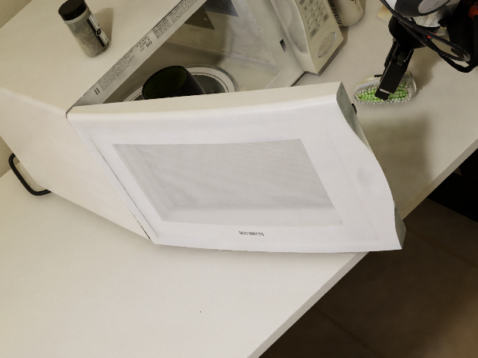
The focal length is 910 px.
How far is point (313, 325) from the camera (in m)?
2.205
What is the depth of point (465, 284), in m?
2.111
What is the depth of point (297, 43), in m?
1.610
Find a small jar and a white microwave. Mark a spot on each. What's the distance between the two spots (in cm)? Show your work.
Small jar: at (89, 35), depth ≈ 137.9 cm
White microwave: at (69, 109), depth ≈ 133.0 cm
Difference in the image plane ≈ 11.5 cm
Depth difference = 137.9 − 133.0 = 4.9 cm
Distance = √(difference in the image plane² + depth difference²) = √(11.5² + 4.9²) = 12.5 cm
